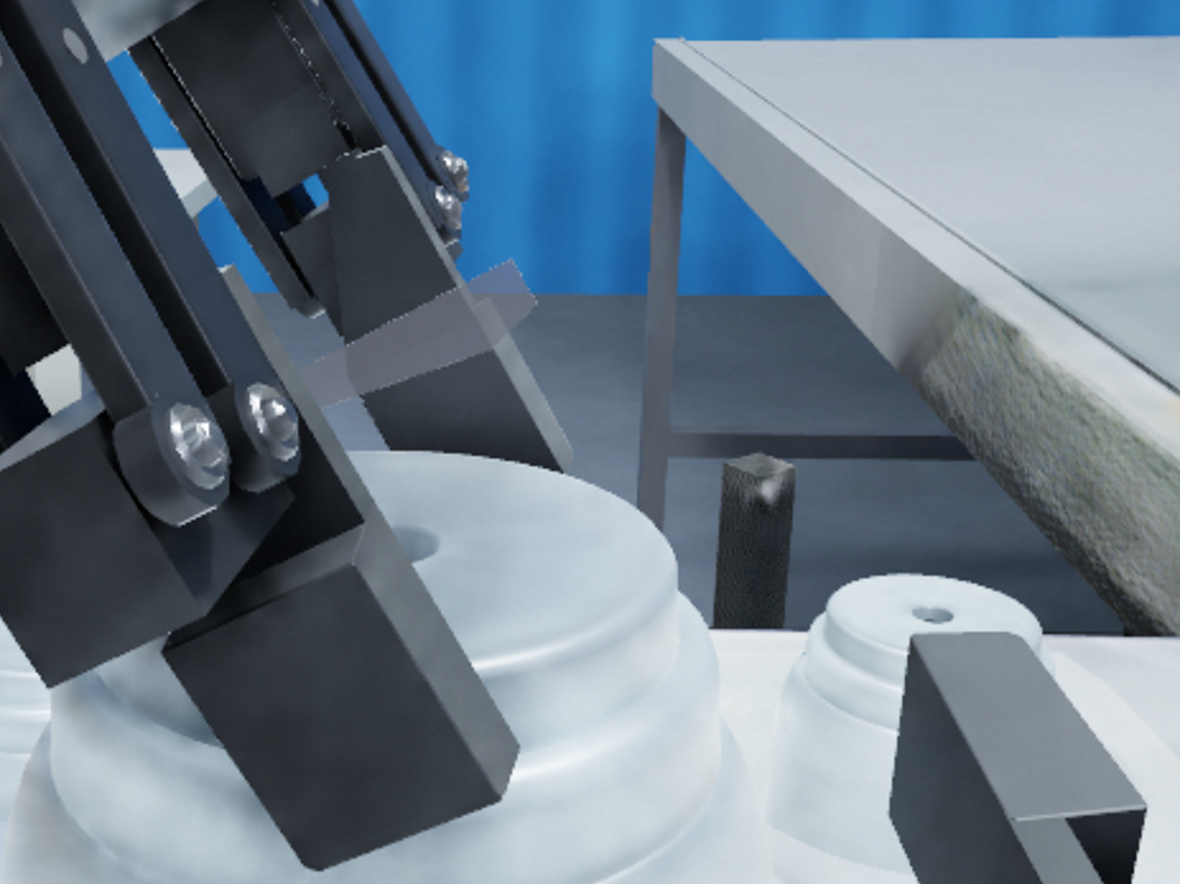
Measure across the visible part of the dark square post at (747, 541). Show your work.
Physical size ≈ 5.0 cm
Endpoints: (718, 540), (790, 544)
Size in pixels = √((790 - 718)² + (544 - 540)²) = 72 px
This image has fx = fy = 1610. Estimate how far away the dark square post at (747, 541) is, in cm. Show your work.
Distance from the camera = focal length × physical size / size in pixels = 1610 × 5.0 / 72 = 111.8 cm
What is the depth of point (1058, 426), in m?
0.778
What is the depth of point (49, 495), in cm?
8.6
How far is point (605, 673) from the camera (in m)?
0.121
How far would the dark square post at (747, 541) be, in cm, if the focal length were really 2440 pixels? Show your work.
Distance from the camera = focal length × physical size / size in pixels = 2440 × 5.0 / 72 = 169.4 cm
